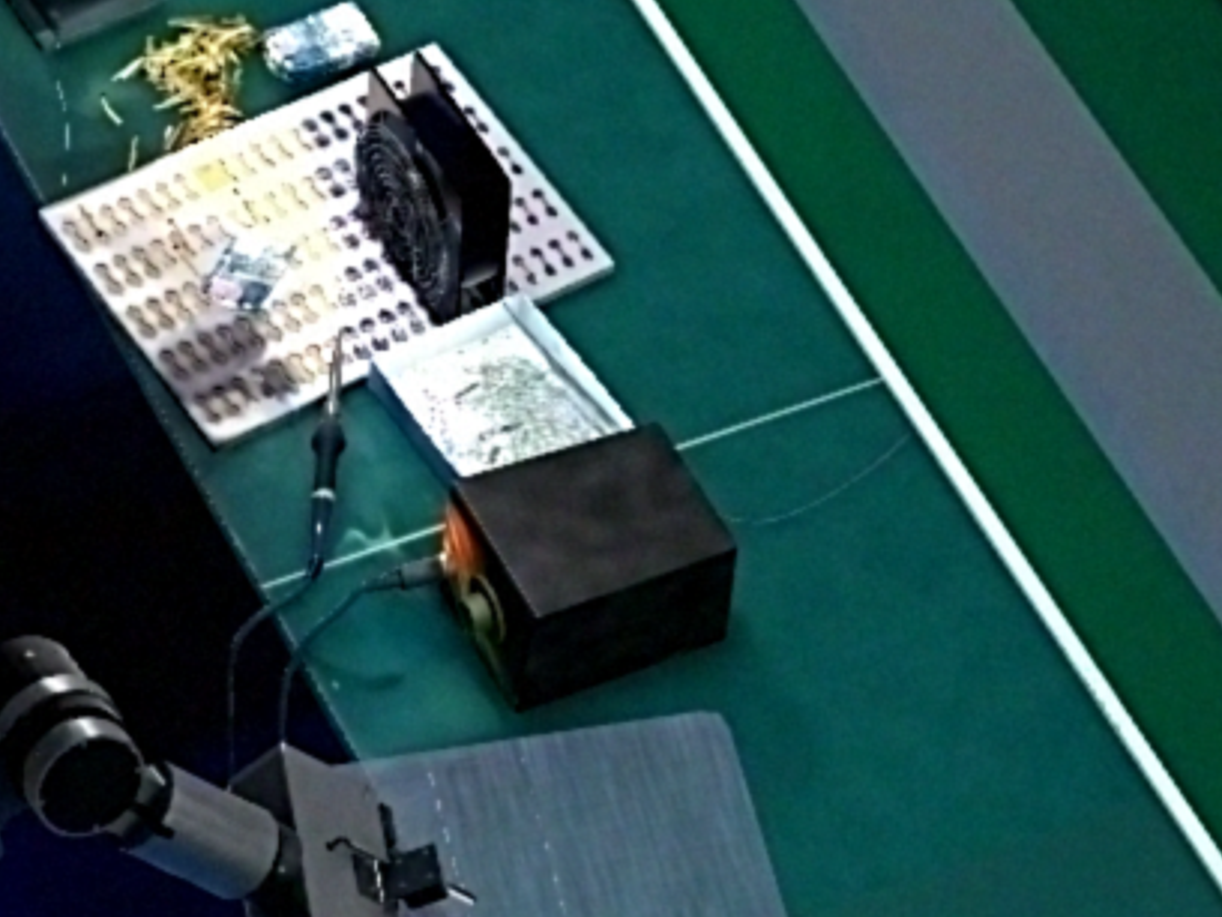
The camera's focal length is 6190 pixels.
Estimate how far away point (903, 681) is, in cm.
408.5
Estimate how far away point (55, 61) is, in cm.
442.4
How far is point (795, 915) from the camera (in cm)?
396.6
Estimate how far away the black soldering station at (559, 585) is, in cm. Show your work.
Physical span ≈ 15.6 cm
Edges: (515, 462), (595, 685)
Span in pixels = √((595 - 515)² + (685 - 462)²) = 237 px
Distance from the camera = focal length · physical span / span in pixels = 6190 · 15.6 / 237 = 407.4 cm
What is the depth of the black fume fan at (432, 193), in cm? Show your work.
Physical span ≈ 16.8 cm
Edges: (366, 93), (501, 296)
Span in pixels = √((501 - 366)² + (296 - 93)²) = 244 px
Distance from the camera = focal length · physical span / span in pixels = 6190 · 16.8 / 244 = 426.2 cm
